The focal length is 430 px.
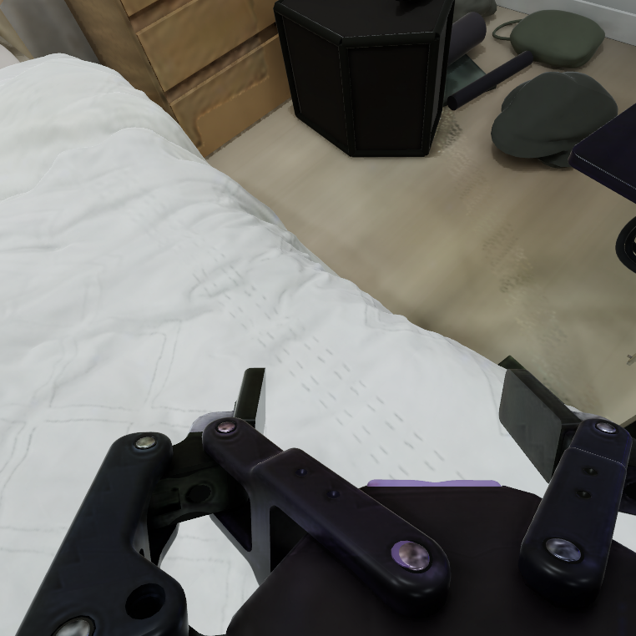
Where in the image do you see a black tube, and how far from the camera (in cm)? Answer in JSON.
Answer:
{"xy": [524, 58], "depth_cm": 169.0}

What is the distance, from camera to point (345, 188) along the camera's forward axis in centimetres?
154.7

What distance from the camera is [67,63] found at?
691 millimetres

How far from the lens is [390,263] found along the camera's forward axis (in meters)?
1.358

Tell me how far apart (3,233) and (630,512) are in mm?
741

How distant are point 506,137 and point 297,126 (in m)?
0.794

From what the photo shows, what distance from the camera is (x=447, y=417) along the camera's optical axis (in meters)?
0.404

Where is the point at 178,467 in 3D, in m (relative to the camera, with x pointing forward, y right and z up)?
(0.106, -0.034, -0.037)

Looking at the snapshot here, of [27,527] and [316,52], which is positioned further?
[316,52]

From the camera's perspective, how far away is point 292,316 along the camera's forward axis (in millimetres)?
484

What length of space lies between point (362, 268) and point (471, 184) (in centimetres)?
49.3

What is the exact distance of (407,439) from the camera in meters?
0.401

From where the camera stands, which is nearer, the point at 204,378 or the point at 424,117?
the point at 204,378

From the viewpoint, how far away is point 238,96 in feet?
5.459

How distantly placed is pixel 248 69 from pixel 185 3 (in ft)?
1.002

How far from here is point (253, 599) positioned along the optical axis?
7.1 cm

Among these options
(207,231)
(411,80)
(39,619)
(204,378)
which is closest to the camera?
(39,619)

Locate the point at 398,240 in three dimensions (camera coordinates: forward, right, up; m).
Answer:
(1.397, 0.259, 0.248)
